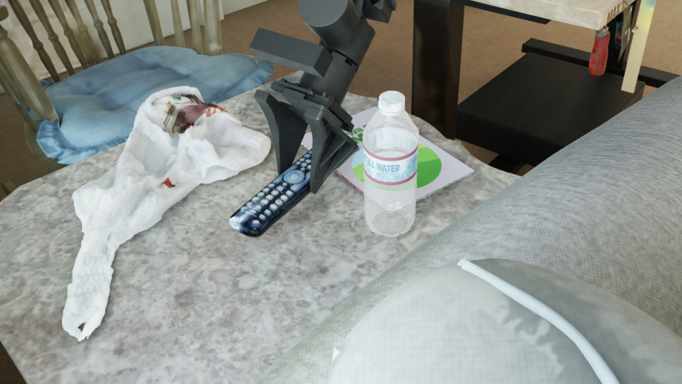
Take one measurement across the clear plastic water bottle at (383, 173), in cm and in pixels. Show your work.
Physical span ≈ 6.2 cm
Endpoints: (363, 173), (416, 174)
Span in pixels = √((416 - 363)² + (174 - 173)²) = 53 px
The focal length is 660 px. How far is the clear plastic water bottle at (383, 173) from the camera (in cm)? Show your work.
Depth = focal length · physical span / span in pixels = 660 · 6.2 / 53 = 77.2 cm
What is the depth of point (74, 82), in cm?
144.7
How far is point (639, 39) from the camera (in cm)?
112.6
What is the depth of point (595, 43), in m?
1.125
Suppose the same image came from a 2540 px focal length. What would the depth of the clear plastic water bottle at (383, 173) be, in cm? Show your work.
Depth = focal length · physical span / span in pixels = 2540 · 6.2 / 53 = 297.1 cm
